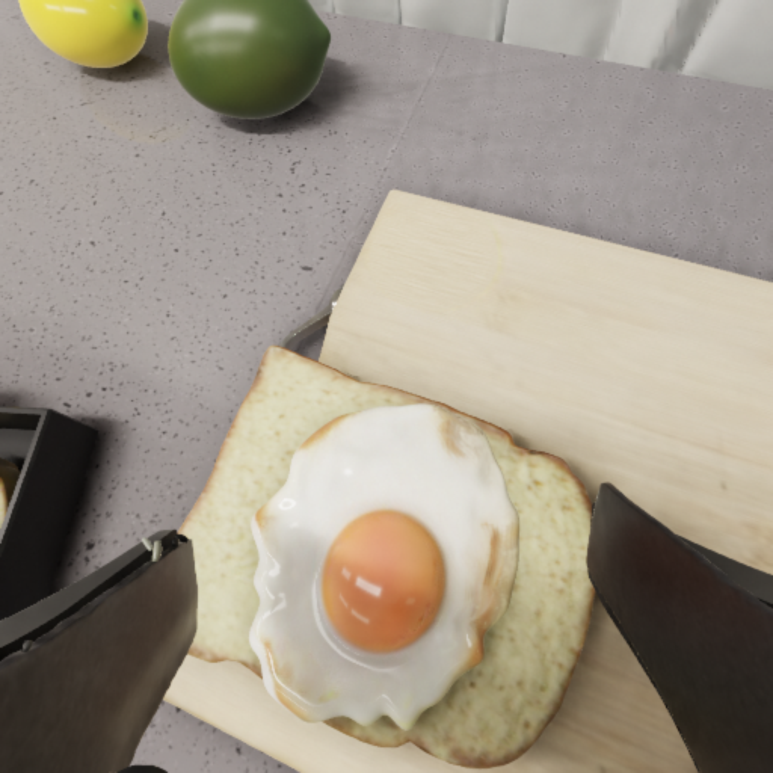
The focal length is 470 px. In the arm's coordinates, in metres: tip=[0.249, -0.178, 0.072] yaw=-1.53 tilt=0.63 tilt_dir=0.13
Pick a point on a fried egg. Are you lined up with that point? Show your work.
Fried egg: pixel (400, 609)
Spot straight below the gripper: (394, 552)
Offset right in the image ≈ 0.001 m
Offset up in the image ≈ -0.016 m
Image right, in the arm's axes = (cos(yaw), sin(yaw)) = (cos(-1.53), sin(-1.53)) = (0.041, -0.999)
Image up, in the arm's axes = (-sin(yaw), cos(yaw)) = (0.999, 0.041)
Move = offset right × image right + offset up × image up = 0.001 × (0.041, -0.999) + (-0.016) × (0.999, 0.041) = (-0.016, -0.002) m
Target = tip + move = (0.249, -0.178) + (-0.016, -0.002) = (0.233, -0.180) m
Length of the move = √((-0.016)² + (-0.002)²) = 0.016 m
Lined up (within 0.02 m)? 0.016 < 0.02, so yes
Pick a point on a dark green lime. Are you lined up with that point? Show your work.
Dark green lime: pixel (278, 67)
Spot straight below the gripper: (394, 552)
Offset right in the image ≈ -0.045 m
Offset up in the image ≈ 0.236 m
Image right, in the arm's axes = (cos(yaw), sin(yaw)) = (cos(-1.53), sin(-1.53)) = (0.041, -0.999)
Image up, in the arm's axes = (-sin(yaw), cos(yaw)) = (0.999, 0.041)
Move = offset right × image right + offset up × image up = -0.045 × (0.041, -0.999) + 0.236 × (0.999, 0.041) = (0.234, 0.055) m
Target = tip + move = (0.249, -0.178) + (0.234, 0.055) = (0.483, -0.123) m
Length of the move = √(0.234² + 0.055²) = 0.240 m
Lined up (within 0.02 m)? 0.240 ≥ 0.02, so no
